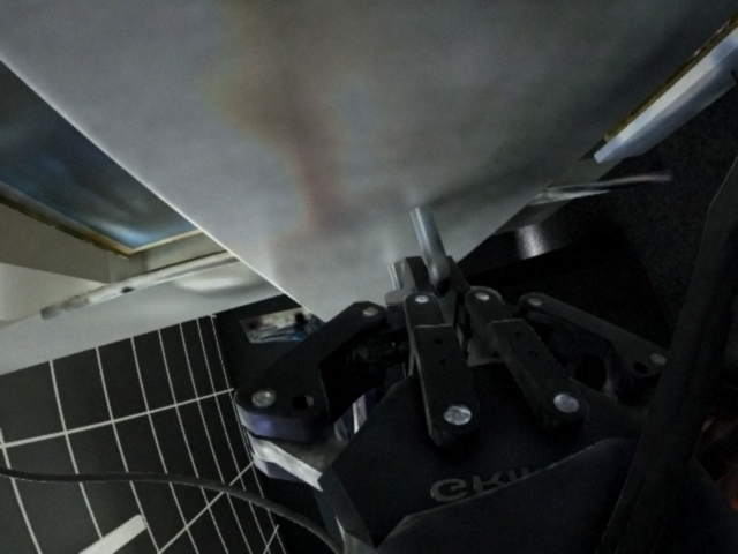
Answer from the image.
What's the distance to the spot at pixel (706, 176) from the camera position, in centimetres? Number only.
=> 56.7
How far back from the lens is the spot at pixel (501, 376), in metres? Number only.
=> 0.094
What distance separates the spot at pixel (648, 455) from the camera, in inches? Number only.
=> 1.2
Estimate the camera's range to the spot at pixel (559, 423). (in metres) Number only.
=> 0.071
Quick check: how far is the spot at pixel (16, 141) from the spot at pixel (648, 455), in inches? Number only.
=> 19.5
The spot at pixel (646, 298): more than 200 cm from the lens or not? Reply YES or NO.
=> NO.
